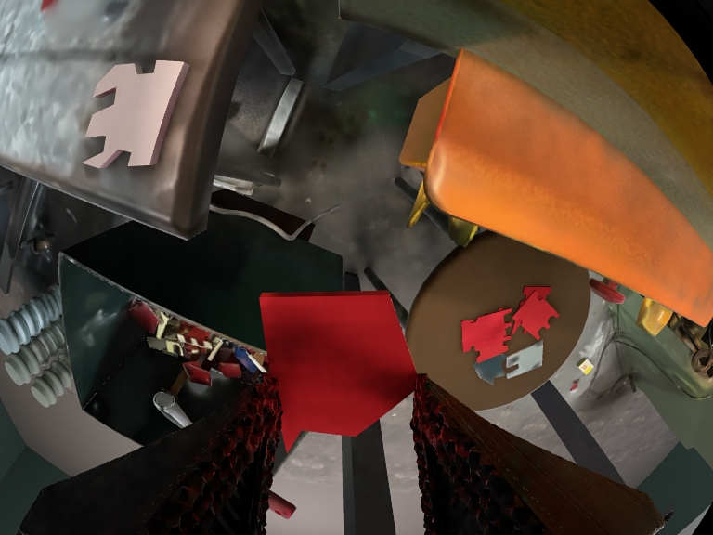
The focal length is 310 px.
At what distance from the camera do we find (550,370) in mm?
433

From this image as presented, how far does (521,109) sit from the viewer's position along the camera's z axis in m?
0.110

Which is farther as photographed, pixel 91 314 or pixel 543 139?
pixel 91 314

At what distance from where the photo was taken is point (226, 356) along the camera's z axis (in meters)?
0.477

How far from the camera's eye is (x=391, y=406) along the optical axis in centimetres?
9.4

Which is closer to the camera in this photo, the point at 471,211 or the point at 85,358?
the point at 471,211

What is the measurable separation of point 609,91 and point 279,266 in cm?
39.6

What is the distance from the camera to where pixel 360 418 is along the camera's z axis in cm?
9.5

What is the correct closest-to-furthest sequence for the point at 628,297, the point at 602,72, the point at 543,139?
1. the point at 602,72
2. the point at 543,139
3. the point at 628,297

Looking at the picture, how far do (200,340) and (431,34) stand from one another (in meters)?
0.441

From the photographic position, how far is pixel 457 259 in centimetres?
35.6

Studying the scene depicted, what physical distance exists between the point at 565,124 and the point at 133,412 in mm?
543

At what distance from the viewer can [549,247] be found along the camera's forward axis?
133 millimetres

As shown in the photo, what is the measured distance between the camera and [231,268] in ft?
1.121

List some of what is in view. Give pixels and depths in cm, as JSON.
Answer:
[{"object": "small pale pink component", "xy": [130, 128], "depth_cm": 9.8}, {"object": "light grey component", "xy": [526, 360], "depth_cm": 41.5}, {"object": "red component", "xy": [334, 360], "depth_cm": 8.5}]

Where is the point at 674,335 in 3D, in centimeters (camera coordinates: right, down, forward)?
(113.0, 24.3, 65.4)

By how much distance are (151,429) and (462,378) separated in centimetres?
45.8

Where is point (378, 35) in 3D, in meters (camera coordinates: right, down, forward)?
(0.037, -0.396, 0.423)
